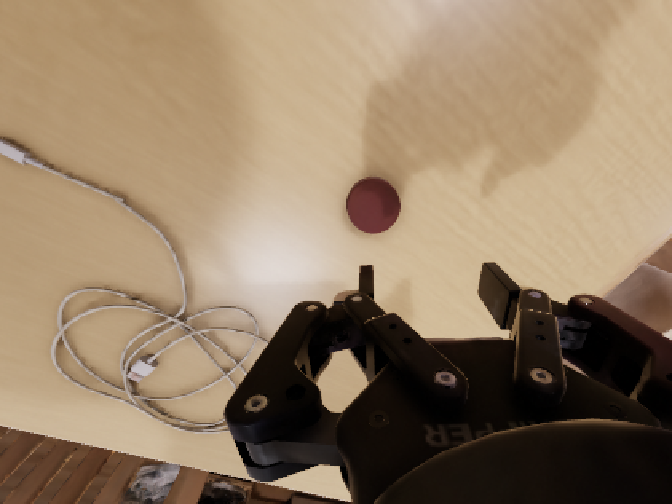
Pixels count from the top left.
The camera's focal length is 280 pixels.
Is the width of the dark maroon bottle cap near [375, 211] above 2 centimeters? Write 1 for yes and 0 for no.

1

What's the camera depth reading for the white charging cable near [15, 152], in centimeters?

17.4 centimeters

